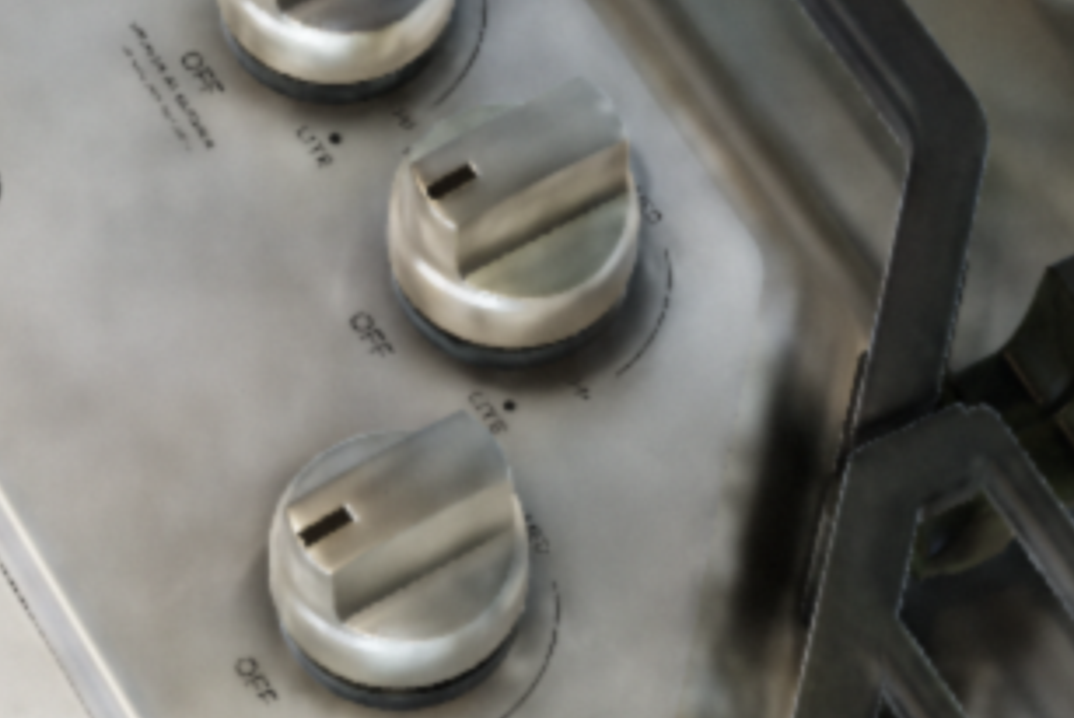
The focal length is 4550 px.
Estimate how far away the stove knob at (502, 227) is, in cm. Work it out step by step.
Physical size: about 4.3 cm
Opposite edges: (392, 259), (636, 189)
Size in pixels = sqrt((636 - 392)^2 + (259 - 189)^2) = 254 px
Depth = focal length * physical size / size in pixels = 4550 * 4.3 / 254 = 77.0 cm
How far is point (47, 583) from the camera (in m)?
0.775
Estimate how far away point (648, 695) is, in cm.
76.1
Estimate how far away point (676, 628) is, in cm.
76.6
